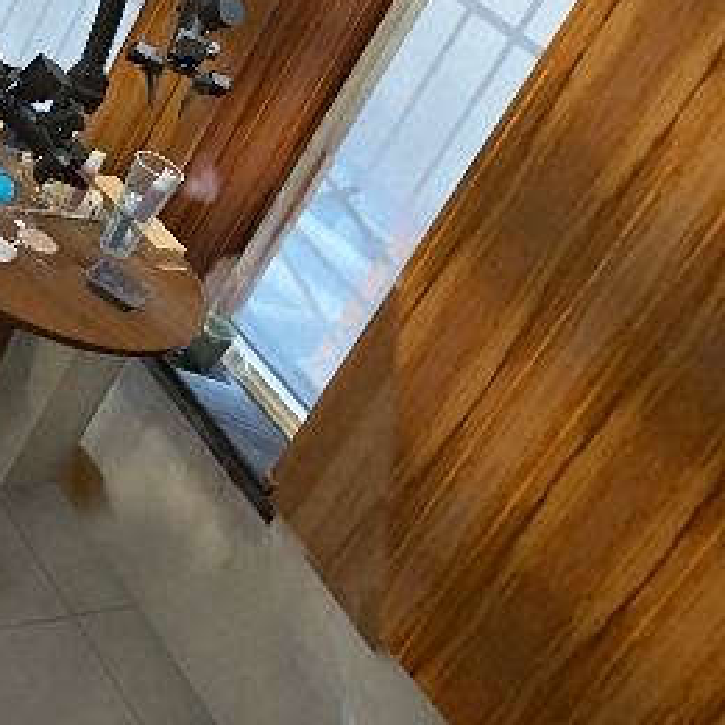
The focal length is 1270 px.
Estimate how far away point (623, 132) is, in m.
2.046
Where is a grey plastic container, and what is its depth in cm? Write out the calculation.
Location: (110, 288)
Endpoints: (89, 267), (143, 303)
Apparent span = √((143 − 89)² + (303 − 267)²) = 65 px
True span ≈ 11.0 cm
Distance = focal length × true span / apparent span = 1270 × 11.0 / 65 = 214.9 cm
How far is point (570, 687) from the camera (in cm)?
200.4
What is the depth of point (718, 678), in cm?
185.3
